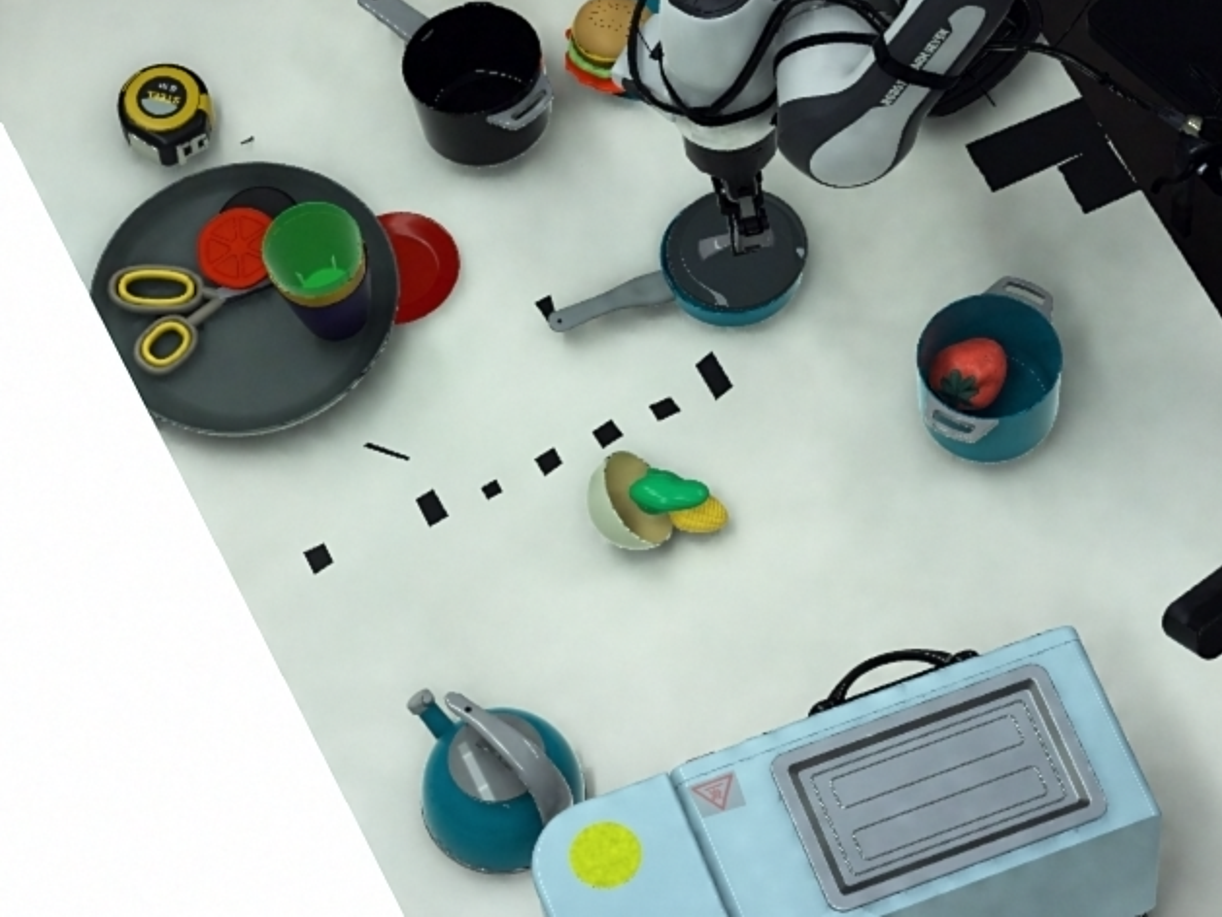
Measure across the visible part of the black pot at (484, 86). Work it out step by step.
Real span ≈ 11.3 cm
Edges: (406, 89), (532, 27)
Apparent span = √((532 − 406)² + (89 − 27)²) = 140 px
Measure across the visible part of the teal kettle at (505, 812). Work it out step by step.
Real span ≈ 12.6 cm
Edges: (490, 707), (514, 874)
Apparent span = √((514 − 490)² + (874 − 707)²) = 169 px
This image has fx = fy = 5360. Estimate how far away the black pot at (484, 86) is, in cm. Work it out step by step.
Distance = focal length × real span / apparent span = 5360 × 11.3 / 140 = 432.6 cm
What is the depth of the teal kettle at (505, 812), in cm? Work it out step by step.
Distance = focal length × real span / apparent span = 5360 × 12.6 / 169 = 399.6 cm
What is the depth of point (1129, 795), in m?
3.824
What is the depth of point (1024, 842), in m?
3.805
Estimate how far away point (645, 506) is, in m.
4.137
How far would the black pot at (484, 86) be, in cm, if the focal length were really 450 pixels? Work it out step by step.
Distance = focal length × real span / apparent span = 450 × 11.3 / 140 = 36.3 cm
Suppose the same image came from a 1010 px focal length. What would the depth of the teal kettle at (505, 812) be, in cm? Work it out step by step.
Distance = focal length × real span / apparent span = 1010 × 12.6 / 169 = 75.3 cm
